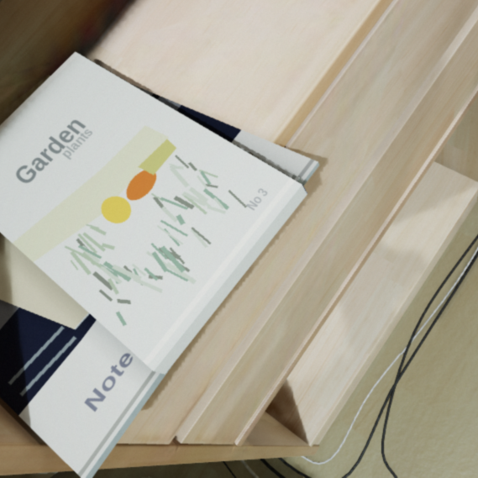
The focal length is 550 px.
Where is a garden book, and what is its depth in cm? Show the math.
Pixel: (159, 181)
Edges: (52, 279), (195, 121)
Size in pixels = √((195 − 52)² + (279 − 121)²) = 213 px
Real size ≈ 12.6 cm
Distance = focal length × real size ÷ size in pixels = 550 × 12.6 ÷ 213 = 32.5 cm
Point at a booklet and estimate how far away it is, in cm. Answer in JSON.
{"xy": [70, 370], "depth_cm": 31.3}
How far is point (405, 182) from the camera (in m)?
0.630
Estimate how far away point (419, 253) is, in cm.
102.0
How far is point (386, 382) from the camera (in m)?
1.034
